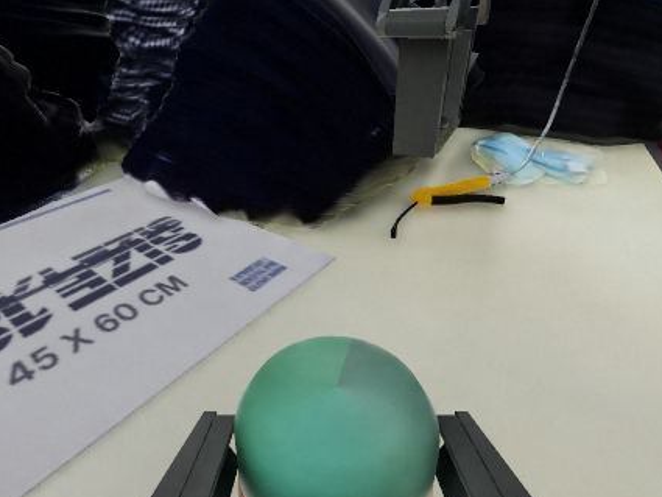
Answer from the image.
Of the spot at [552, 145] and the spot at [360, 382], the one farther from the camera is the spot at [552, 145].
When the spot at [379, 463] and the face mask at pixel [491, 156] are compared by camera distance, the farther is the face mask at pixel [491, 156].
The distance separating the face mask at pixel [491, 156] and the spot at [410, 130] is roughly 61.4 cm.
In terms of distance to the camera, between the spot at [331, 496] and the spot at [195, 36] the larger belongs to the spot at [195, 36].
